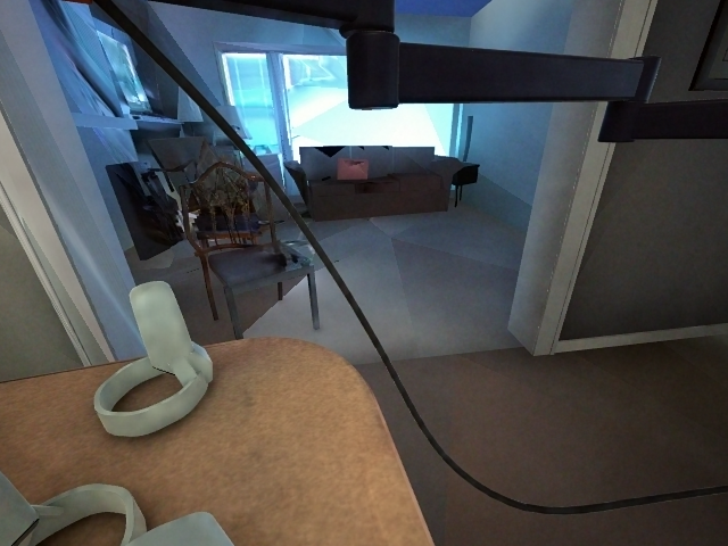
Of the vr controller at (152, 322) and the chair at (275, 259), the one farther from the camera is the chair.
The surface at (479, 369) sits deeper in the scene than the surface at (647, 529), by 61.7 centimetres.
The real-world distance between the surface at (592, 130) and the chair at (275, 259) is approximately 147.7 centimetres.
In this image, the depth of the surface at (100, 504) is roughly 22.6 centimetres.
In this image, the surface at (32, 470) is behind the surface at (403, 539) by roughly 6.0 centimetres.
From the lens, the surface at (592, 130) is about 108.5 centimetres away.
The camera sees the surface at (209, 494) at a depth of 24.0 centimetres.
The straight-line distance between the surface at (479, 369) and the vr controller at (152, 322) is 145.5 centimetres.
